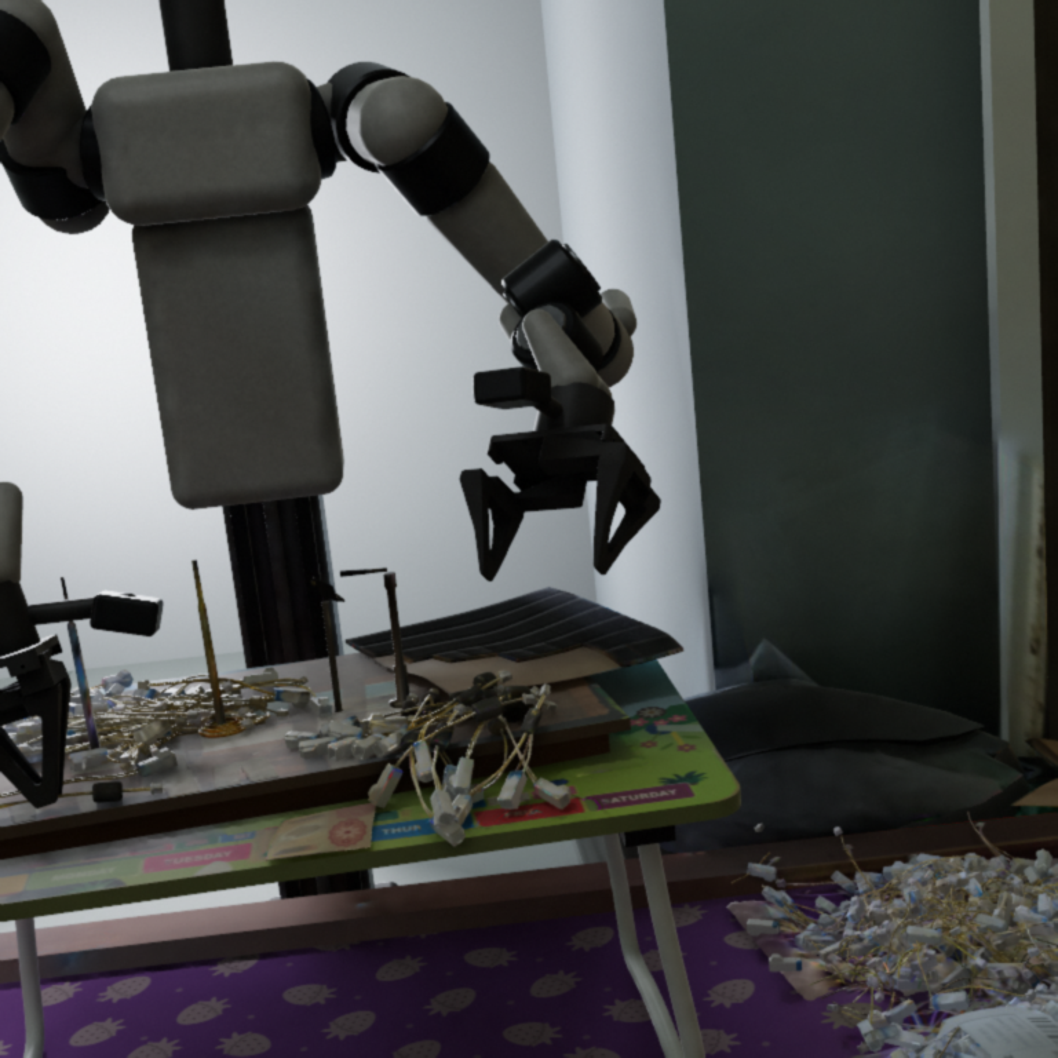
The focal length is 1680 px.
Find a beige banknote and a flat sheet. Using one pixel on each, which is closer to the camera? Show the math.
Beige banknote: pixel (292, 841), depth ≈ 108.9 cm
Flat sheet: pixel (583, 655), depth ≈ 130.6 cm
Compare the depths: 108.9 < 130.6
Answer: beige banknote
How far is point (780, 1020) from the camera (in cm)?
131.7
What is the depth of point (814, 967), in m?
1.38
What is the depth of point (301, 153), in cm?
154.1
